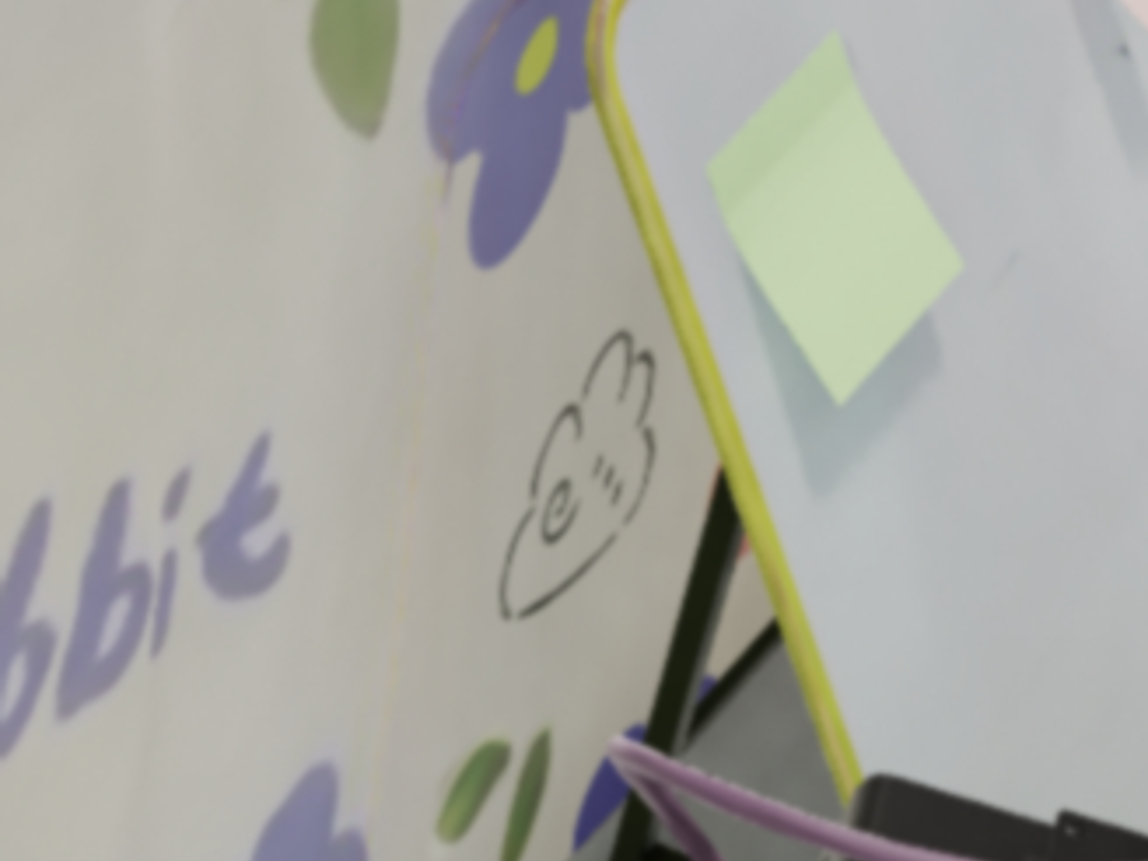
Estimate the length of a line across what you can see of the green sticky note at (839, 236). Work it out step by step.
Physical size ≈ 7.5 cm
Endpoints: (766, 103), (898, 342)
Size in pixels = sqrt((898 - 766)^2 + (342 - 103)^2) = 273 px
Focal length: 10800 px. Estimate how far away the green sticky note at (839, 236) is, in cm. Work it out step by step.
Distance = focal length * physical size / size in pixels = 10800 * 7.5 / 273 = 296.7 cm
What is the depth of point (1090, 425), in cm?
300.4
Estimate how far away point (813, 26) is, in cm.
289.0
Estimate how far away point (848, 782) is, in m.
2.89
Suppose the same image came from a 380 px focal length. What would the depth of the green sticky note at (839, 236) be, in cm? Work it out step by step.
Distance = focal length * physical size / size in pixels = 380 * 7.5 / 273 = 10.4 cm
